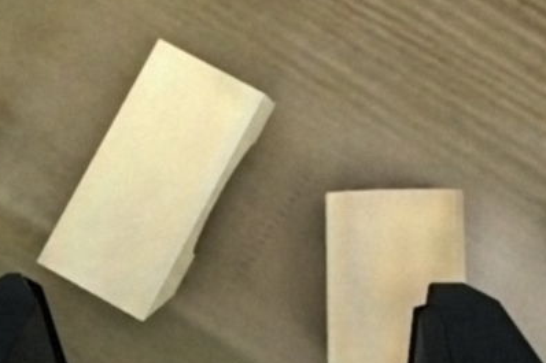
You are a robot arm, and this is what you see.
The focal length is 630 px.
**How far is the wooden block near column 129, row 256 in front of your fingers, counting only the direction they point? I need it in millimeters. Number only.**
46

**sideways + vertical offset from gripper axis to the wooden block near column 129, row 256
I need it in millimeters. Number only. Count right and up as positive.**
(-31, -27)

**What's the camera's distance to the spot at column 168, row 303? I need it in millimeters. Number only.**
173

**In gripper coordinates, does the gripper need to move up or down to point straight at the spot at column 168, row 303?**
down

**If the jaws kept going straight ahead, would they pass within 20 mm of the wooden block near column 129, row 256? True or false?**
False.

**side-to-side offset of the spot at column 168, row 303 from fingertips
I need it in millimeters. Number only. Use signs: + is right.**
-28

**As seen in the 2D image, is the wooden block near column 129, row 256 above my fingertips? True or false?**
True.

